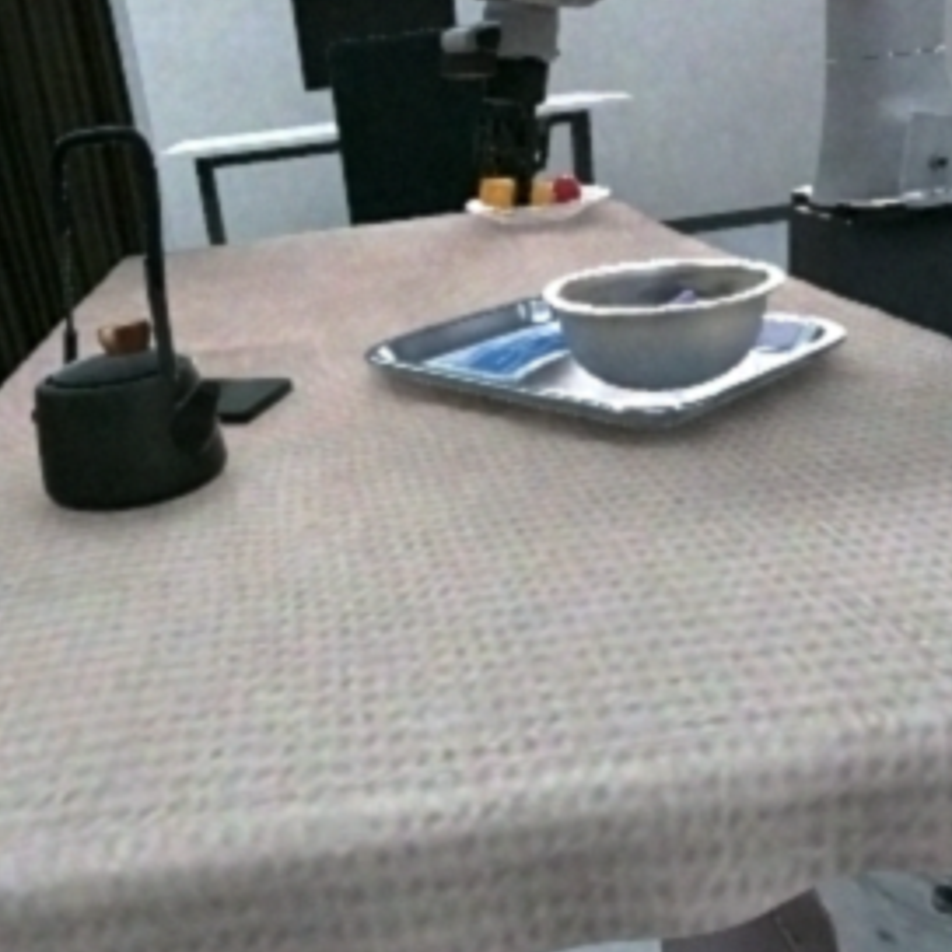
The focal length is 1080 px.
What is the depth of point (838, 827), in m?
0.32
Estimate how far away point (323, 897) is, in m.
0.30
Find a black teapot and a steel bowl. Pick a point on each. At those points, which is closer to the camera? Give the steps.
Black teapot: pixel (173, 418), depth ~ 52.6 cm
Steel bowl: pixel (607, 337), depth ~ 58.3 cm
Compare the depths: 52.6 < 58.3
Closer: black teapot
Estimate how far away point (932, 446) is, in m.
0.49
